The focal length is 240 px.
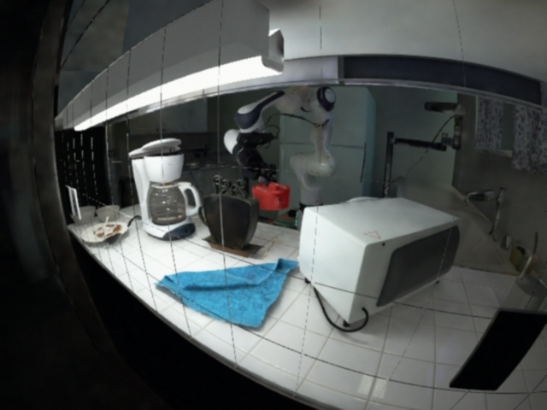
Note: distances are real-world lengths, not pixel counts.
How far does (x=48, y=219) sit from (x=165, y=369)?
0.966 m

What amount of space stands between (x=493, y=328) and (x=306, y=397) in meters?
0.278

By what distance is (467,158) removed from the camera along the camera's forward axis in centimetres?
160.5

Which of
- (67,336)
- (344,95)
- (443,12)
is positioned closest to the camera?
(443,12)

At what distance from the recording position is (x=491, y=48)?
0.190 metres

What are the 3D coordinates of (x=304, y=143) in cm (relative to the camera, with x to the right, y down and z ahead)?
(29.4, -58.4, 218.3)

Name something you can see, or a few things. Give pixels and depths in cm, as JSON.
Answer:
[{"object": "glass coffee carafe", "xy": [175, 202], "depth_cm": 80.6}, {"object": "red round container", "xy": [264, 192], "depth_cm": 72.1}, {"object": "dark table clock", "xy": [247, 206], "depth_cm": 66.8}]

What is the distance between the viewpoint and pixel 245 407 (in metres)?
0.394

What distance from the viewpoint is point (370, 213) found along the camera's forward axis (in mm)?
519

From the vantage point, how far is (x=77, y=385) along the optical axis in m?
0.786

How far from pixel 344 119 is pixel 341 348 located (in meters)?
1.921

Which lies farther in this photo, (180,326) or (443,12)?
(180,326)

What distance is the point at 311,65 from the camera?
1.443ft

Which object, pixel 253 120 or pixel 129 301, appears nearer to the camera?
pixel 129 301

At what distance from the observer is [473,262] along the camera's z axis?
23.78 inches

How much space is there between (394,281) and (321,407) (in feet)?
0.849

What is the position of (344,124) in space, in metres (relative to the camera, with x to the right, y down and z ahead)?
(0.616, -0.706, 1.942)

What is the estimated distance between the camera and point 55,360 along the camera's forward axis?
2.903 ft
